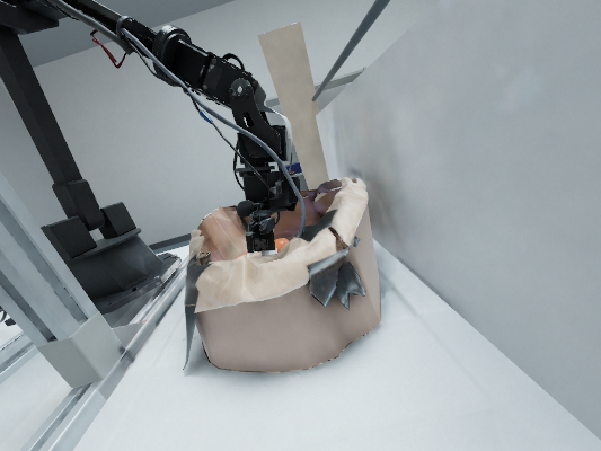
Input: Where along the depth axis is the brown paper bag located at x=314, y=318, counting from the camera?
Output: 15.7 cm
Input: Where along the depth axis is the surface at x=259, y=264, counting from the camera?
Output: 16.8 cm
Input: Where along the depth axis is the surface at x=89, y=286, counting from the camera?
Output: 26.7 cm
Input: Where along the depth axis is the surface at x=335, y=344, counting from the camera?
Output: 16.5 cm
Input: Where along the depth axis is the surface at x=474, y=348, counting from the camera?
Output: 14.9 cm
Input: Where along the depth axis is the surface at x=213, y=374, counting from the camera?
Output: 17.3 cm
